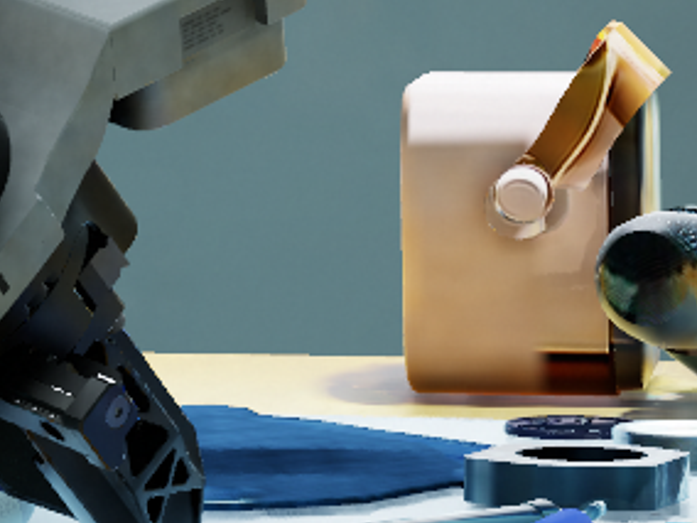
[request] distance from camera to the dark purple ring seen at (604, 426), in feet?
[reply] The dark purple ring seen at (604, 426) sits about 4.8 feet away.
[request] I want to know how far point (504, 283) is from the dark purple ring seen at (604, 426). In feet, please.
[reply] About 0.3 feet apart.
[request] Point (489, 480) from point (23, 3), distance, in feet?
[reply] Estimated: 0.9 feet.
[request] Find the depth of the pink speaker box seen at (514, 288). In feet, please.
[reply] 5.1 feet or so.
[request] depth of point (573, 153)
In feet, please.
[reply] I'd say 5.0 feet.
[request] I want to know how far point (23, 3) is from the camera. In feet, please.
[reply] Somewhere near 3.6 feet.
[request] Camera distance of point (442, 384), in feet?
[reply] That's 5.1 feet.
